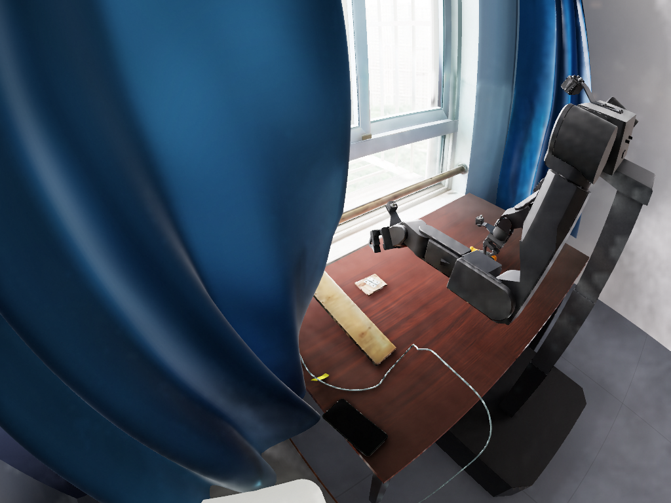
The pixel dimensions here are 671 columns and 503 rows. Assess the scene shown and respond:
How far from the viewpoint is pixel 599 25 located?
3.447 feet

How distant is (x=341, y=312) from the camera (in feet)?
2.932

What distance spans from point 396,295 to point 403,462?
54.0 centimetres

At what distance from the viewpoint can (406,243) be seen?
2.774 feet

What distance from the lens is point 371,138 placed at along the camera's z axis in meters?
1.145

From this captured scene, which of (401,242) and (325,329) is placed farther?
(325,329)

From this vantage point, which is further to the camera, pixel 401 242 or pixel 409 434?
pixel 401 242

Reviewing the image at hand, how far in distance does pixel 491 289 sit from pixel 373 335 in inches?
14.52

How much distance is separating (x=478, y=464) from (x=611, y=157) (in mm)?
1152

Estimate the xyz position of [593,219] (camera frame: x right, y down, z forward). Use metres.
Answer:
(1.708, -0.210, 1.648)

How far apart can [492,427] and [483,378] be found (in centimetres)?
52.8

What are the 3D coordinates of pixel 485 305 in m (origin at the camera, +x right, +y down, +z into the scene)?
(0.318, 0.115, 0.628)

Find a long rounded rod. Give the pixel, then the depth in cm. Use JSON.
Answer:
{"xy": [360, 211], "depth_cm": 117.0}

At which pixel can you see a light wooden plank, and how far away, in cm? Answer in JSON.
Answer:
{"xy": [360, 323], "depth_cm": 88.1}

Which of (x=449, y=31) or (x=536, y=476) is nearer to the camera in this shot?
(x=536, y=476)

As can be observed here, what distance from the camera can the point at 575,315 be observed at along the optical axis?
70.7 centimetres

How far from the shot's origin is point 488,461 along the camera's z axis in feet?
3.094

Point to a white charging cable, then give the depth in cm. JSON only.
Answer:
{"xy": [321, 377], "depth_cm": 80.0}

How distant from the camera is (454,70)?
122.0 centimetres

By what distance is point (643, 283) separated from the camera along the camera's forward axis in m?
1.421
